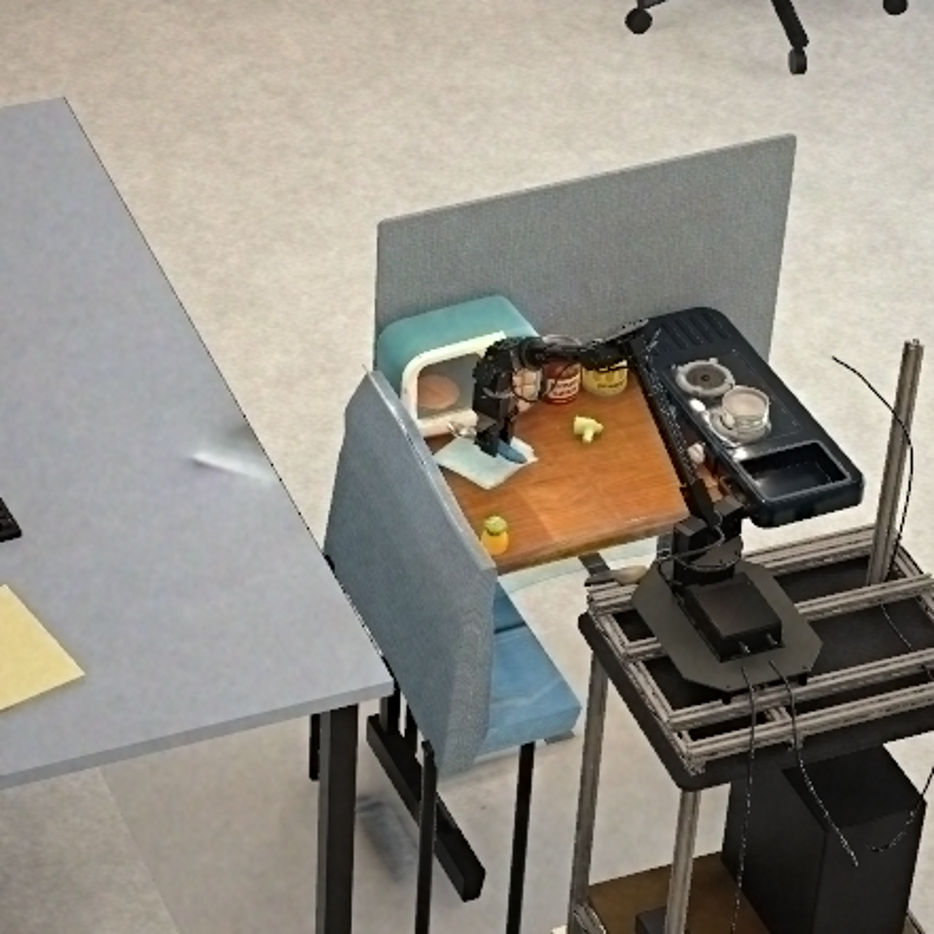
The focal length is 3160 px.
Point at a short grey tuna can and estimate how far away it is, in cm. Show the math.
Pixel: (744, 405)
Opposite edges: (722, 408), (768, 408)
Size in the image = 768 − 722 = 46 px
Physical size ≈ 6.9 cm
Depth = focal length × physical size ÷ size in the image = 3160 × 6.9 ÷ 46 = 474.0 cm
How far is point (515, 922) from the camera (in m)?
4.69
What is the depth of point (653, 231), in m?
4.67
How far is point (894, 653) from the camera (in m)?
4.25
